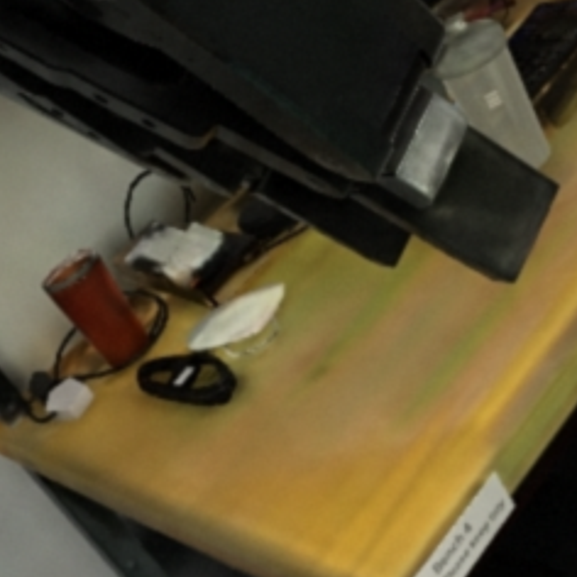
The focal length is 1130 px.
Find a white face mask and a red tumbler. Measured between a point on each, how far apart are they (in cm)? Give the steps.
White face mask: pixel (233, 328), depth ≈ 147.4 cm
Red tumbler: pixel (81, 301), depth ≈ 150.7 cm
Offset in the image plane ≈ 20.8 cm
Depth offset = 150.7 − 147.4 = 3.3 cm
Distance = √(offset in the image plane² + depth offset²) = √(20.8² + 3.3²) = 21.1 cm
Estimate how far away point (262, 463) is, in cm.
122.7
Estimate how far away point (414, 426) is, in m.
1.149
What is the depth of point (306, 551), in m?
1.076
